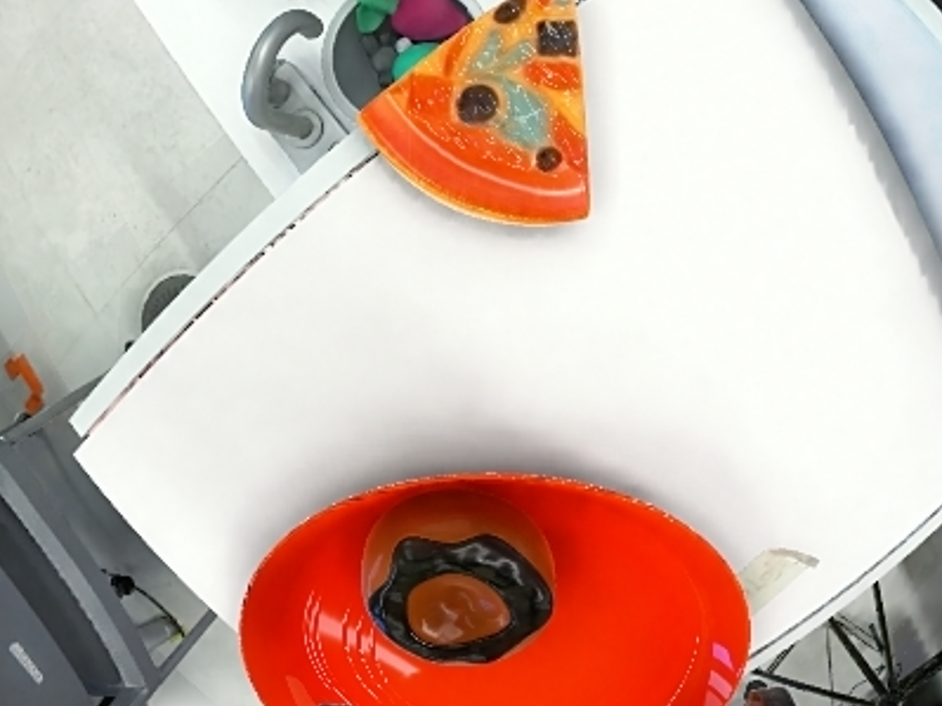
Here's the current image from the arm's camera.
Operator: Tell me how far the end effector's fingertips are from the donut at (485, 586). Tell me briefly.
Robot: Distance from the fingertips to the donut at (485, 586): 0.053 metres.
Operator: how far forward along the approach axis is the toy pizza slice at (499, 72) relative to the finger tips
Answer in a sentence.
Robot: Only counting the approach direction, the toy pizza slice at (499, 72) is forward of the fingertip plane by 0.063 metres.
Operator: Distance of the spot at (518, 381) from the gripper fingertips? Answer in a sentence.
Robot: The spot at (518, 381) sits 0.090 metres from the gripper's fingertips.
Operator: Sideways adjustment for the toy pizza slice at (499, 72)? Answer in a sentence.
Robot: The lateral move that lines the hand up with the toy pizza slice at (499, 72) is 0.011 metres left.
